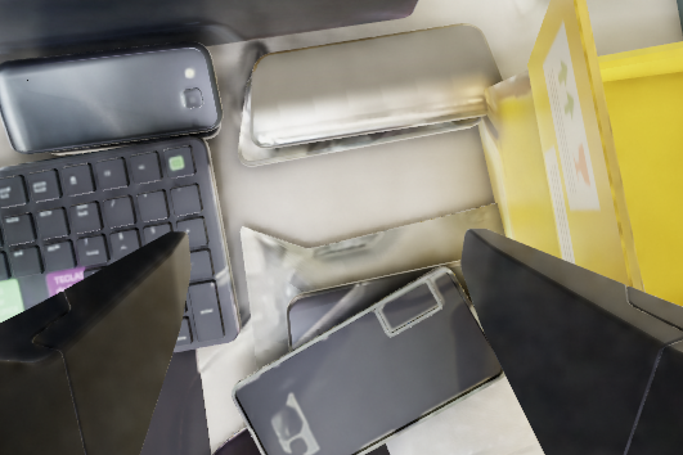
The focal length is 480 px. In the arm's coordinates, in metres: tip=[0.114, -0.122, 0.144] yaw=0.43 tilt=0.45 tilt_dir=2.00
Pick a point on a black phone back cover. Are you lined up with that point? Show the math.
Black phone back cover: at (351, 386)
Going straight down, the gripper lands at: (301, 232)
Gap right in the picture ~ 0.027 m
Gap up in the picture ~ -0.085 m
Picture right, in the arm's axes = (cos(yaw), sin(yaw)) = (cos(0.43), sin(0.43)) = (0.909, 0.417)
Picture up, in the arm's axes = (-sin(yaw), cos(yaw)) = (-0.417, 0.909)
Move = gap right * picture right + gap up * picture up = 0.027 * (0.909, 0.417) + (-0.085) * (-0.417, 0.909) = (0.060, -0.066) m
Target = tip + move = (0.114, -0.122) + (0.060, -0.066) = (0.174, -0.188) m
Length of the move = sqrt(0.060**2 + (-0.066)**2) = 0.089 m
Lined up (within 0.02 m)? 0.089 >= 0.02, so no
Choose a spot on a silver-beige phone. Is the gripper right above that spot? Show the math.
Silver-beige phone: at (313, 81)
Going straight down, the gripper lands at: (301, 232)
Gap right in the picture ~ 0.008 m
Gap up in the picture ~ 0.090 m
Picture right, in the arm's axes = (cos(yaw), sin(yaw)) = (cos(0.43), sin(0.43)) = (0.909, 0.417)
Picture up, in the arm's axes = (-sin(yaw), cos(yaw)) = (-0.417, 0.909)
Move = gap right * picture right + gap up * picture up = 0.008 * (0.909, 0.417) + 0.090 * (-0.417, 0.909) = (-0.030, 0.085) m
Target = tip + move = (0.114, -0.122) + (-0.030, 0.085) = (0.084, -0.037) m
Length of the move = sqrt((-0.030)**2 + 0.085**2) = 0.090 m
Lined up (within 0.02 m)? 0.090 >= 0.02, so no
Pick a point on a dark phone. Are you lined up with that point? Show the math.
Dark phone: at (37, 107)
Going straight down, the gripper lands at: (301, 232)
Gap right in the picture ~ -0.151 m
Gap up in the picture ~ 0.074 m
Picture right, in the arm's axes = (cos(yaw), sin(yaw)) = (cos(0.43), sin(0.43)) = (0.909, 0.417)
Picture up, in the arm's axes = (-sin(yaw), cos(yaw)) = (-0.417, 0.909)
Move = gap right * picture right + gap up * picture up = -0.151 * (0.909, 0.417) + 0.074 * (-0.417, 0.909) = (-0.168, 0.004) m
Target = tip + move = (0.114, -0.122) + (-0.168, 0.004) = (-0.054, -0.118) m
Length of the move = sqrt((-0.168)**2 + 0.004**2) = 0.168 m
Lined up (within 0.02 m)? 0.168 >= 0.02, so no
